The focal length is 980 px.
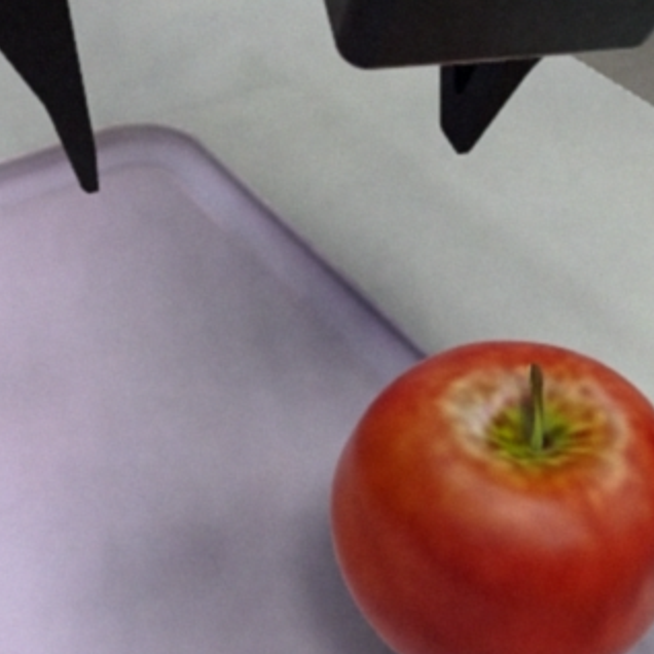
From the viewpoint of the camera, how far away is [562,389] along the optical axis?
0.749 ft

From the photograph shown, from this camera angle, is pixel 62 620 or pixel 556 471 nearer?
pixel 556 471

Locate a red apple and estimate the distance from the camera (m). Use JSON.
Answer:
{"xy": [517, 550], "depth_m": 0.198}

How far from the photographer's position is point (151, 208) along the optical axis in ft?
1.24

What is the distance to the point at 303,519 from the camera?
0.922 ft

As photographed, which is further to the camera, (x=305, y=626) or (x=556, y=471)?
(x=305, y=626)

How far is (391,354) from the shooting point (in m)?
0.32

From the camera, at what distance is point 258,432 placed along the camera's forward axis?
0.30 m

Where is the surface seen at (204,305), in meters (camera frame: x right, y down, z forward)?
(-0.042, -0.008, 0.341)

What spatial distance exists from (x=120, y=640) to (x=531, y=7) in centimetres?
20.2

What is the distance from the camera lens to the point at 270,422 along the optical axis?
1.002ft

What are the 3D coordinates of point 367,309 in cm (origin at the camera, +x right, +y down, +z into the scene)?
(1.4, -0.6, 32.8)

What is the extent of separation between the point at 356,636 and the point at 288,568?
0.087 ft

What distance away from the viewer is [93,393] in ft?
1.02

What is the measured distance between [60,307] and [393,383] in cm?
14.7

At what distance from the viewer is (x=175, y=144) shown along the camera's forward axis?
1.296ft

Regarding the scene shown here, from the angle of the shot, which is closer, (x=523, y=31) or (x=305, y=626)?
(x=523, y=31)

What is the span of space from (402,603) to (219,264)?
174 millimetres
